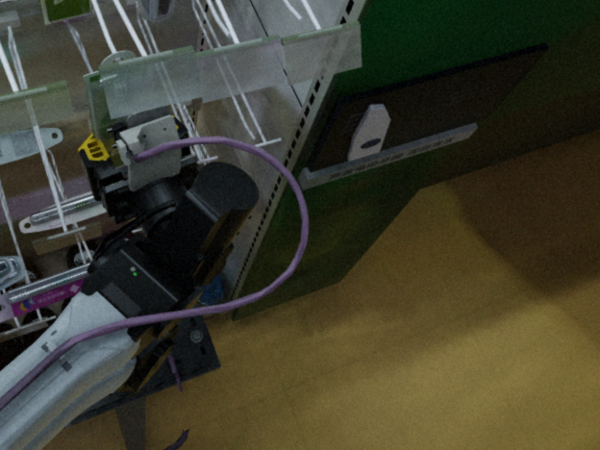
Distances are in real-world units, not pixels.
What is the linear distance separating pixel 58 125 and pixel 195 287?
29.61 inches

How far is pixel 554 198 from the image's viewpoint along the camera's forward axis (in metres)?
2.278

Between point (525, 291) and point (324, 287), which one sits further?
point (525, 291)

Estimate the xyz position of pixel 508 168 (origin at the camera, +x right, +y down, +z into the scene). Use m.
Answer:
(0.717, -0.196, 2.287)

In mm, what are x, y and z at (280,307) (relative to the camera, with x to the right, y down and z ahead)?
(-58, 237, 1931)

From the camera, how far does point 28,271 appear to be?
1.658m

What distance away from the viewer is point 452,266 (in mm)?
2097

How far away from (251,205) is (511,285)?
171.7 centimetres

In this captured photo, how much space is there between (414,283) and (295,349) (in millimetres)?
433

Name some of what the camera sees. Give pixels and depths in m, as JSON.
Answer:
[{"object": "magenta pack", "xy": [12, 298], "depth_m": 1.051}]

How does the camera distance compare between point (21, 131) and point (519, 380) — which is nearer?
point (21, 131)

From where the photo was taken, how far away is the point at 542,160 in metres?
2.332

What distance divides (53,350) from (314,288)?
55.66 inches

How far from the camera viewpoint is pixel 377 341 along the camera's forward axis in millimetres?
1953

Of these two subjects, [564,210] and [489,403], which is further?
[564,210]

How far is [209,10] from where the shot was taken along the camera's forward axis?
106.9 centimetres

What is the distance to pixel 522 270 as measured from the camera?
214.4 centimetres

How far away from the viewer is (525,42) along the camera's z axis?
2.933ft
